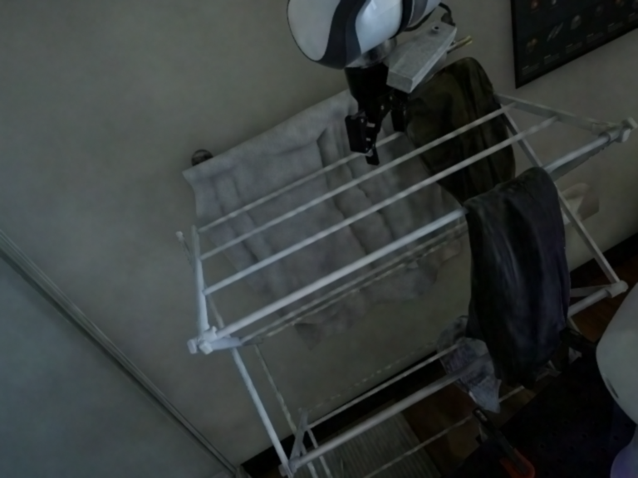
Query: From the camera, how far is pixel [283, 243]? Roughly is fine.
Result: 96 cm
Query: I need the actual distance from the dark cloth located at [503, 285] to the drying rack located at [602, 129], not the on-screen one. Roughly is fine.
Result: 29 cm
Query: Would you say the dark cloth located at [503, 285] or pixel [284, 32] is farther from the camera?
Result: pixel [284, 32]
